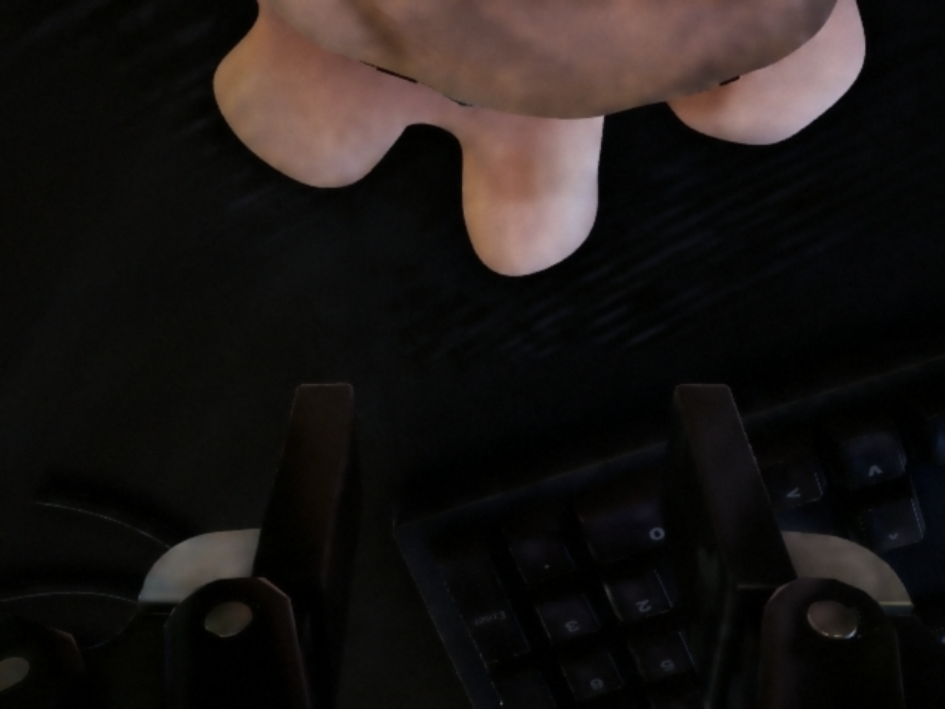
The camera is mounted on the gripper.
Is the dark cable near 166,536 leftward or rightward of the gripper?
The dark cable near 166,536 lies to the gripper's left.
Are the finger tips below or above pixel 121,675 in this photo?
The finger tips appear above pixel 121,675 in the photo.
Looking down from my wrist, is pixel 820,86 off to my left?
No
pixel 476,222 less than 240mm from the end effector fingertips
Yes
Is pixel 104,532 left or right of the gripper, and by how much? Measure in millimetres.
Seen from the wrist camera, pixel 104,532 is offset from the fingertips by 113mm to the left.
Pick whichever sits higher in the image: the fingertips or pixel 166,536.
In the image, the fingertips appear higher than pixel 166,536.
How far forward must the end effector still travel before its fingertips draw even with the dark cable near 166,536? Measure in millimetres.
The remaining forward travel before the fingers are even with the dark cable near 166,536 is 103mm.
